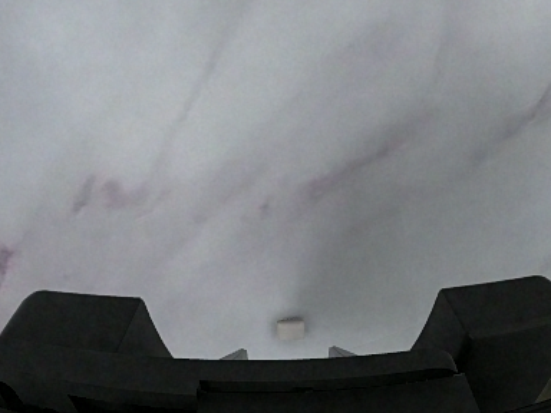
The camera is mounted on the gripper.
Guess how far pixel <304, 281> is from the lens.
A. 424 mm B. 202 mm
B.
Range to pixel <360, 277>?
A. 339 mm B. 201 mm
B.
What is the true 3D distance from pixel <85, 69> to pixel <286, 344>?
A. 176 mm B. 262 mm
A.
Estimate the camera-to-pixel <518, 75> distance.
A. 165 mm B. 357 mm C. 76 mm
A.
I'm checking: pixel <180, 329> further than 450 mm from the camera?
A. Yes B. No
B.
